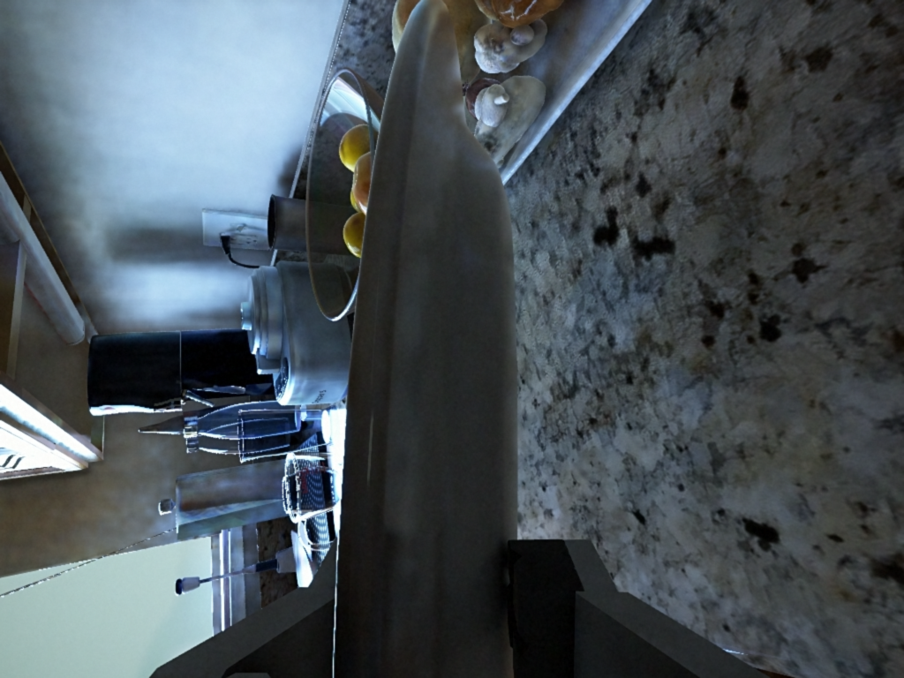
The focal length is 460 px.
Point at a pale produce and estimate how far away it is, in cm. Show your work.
Pixel: (514, 110)
Edge pixels: (478, 94), (526, 129)
Size in pixels = √((526 − 478)² + (129 − 94)²) = 59 px
True size ≈ 4.8 cm
Distance from the camera = focal length × true size / size in pixels = 460 × 4.8 / 59 = 37.4 cm
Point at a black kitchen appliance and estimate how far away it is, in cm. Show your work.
Pixel: (223, 362)
Edge pixels: (178, 331), (181, 407)
Size in pixels = √((181 − 178)² + (407 − 331)²) = 76 px
True size ≈ 15.5 cm
Distance from the camera = focal length × true size / size in pixels = 460 × 15.5 / 76 = 93.8 cm
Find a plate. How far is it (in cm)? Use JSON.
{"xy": [389, 611], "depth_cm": 4.7}
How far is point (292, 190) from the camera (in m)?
0.787
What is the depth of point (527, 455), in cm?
40.6
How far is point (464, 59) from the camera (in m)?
0.384
